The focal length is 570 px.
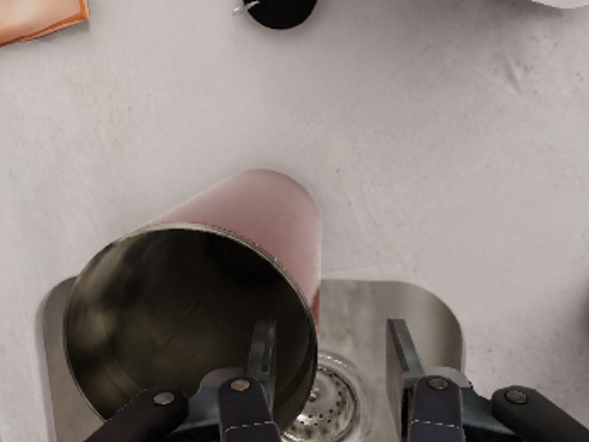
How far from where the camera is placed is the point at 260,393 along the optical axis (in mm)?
145

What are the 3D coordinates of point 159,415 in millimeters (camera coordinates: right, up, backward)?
(-32, -46, -137)

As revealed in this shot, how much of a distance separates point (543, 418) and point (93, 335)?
154 millimetres

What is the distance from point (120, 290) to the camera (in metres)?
0.227

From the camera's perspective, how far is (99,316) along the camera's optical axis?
21.4 cm

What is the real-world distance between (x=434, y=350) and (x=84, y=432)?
11.38 inches

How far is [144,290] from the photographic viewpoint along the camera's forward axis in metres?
0.248

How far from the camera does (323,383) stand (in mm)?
555

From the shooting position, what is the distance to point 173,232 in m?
0.268

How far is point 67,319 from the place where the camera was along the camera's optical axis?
0.194 meters

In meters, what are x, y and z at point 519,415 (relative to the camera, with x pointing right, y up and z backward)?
(0.053, -0.046, -0.134)

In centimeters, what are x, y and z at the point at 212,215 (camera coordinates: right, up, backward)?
(-2.8, 0.2, -19.4)

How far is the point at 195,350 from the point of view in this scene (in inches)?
10.10

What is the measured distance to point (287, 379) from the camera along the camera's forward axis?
8.58 inches
